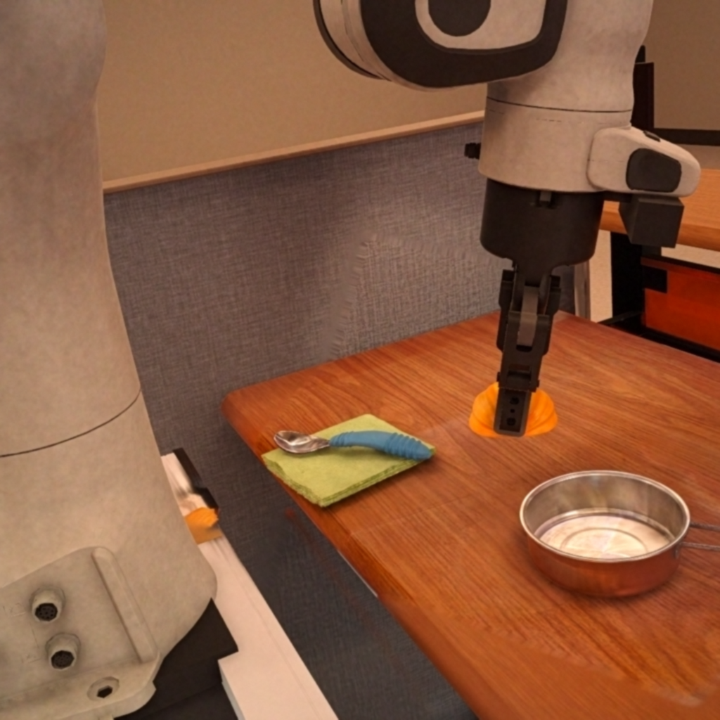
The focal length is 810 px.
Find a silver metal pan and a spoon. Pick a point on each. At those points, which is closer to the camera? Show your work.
Silver metal pan: at (636, 534), depth ≈ 51.5 cm
Spoon: at (401, 441), depth ≈ 62.2 cm
Comparison: 51.5 < 62.2
Closer: silver metal pan
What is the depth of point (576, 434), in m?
0.648
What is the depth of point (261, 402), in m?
0.794
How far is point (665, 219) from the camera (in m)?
0.469
